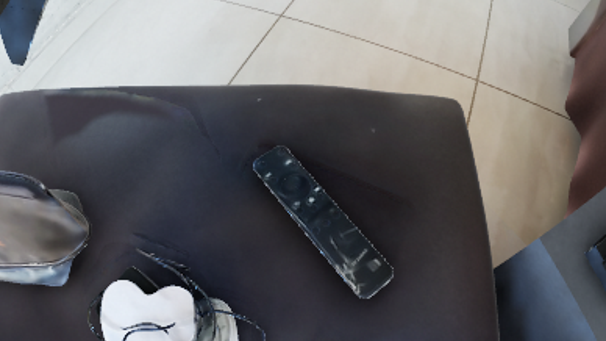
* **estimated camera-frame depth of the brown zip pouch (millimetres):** 258
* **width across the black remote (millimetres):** 34
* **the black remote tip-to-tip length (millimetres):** 148
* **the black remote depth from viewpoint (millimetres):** 317
